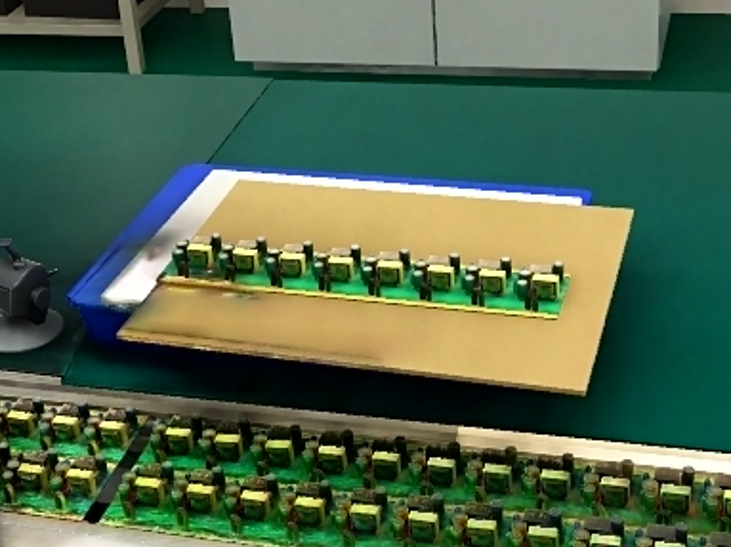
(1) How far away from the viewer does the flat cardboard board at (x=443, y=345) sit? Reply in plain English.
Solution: The camera sees the flat cardboard board at (x=443, y=345) at a depth of 0.794 m.
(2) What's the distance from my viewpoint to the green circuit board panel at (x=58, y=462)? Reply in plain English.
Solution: The green circuit board panel at (x=58, y=462) appears at a camera distance of 0.816 m.
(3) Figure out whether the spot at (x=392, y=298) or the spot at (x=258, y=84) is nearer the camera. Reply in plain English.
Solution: Between the spot at (x=258, y=84) and the spot at (x=392, y=298), the one closer to the camera is the spot at (x=392, y=298).
